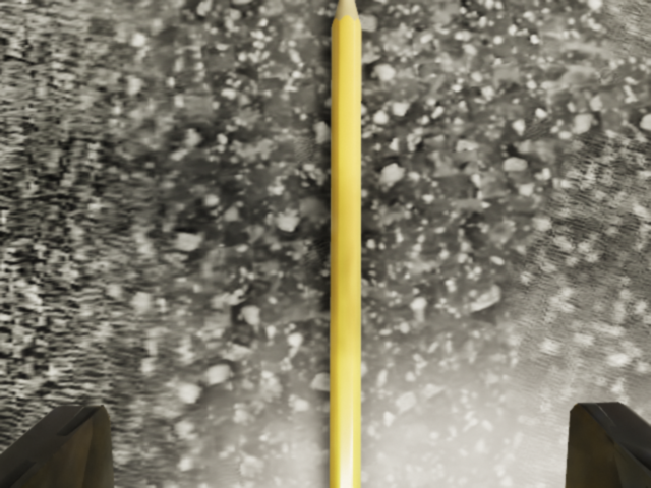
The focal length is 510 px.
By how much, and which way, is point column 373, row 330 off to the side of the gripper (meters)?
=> 0.01 m right
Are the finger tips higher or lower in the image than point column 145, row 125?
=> Lower
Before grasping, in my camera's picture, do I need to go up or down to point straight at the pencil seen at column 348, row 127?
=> Up
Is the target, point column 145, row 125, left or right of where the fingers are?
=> Left
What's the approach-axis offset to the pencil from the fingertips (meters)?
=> About 0.05 m
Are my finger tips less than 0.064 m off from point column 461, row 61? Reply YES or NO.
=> NO
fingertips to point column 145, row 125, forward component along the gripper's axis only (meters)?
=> About 0.06 m
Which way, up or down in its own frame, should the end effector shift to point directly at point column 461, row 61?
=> Up
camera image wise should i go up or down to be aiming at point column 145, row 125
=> Up
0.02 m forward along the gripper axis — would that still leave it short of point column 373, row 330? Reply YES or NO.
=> YES
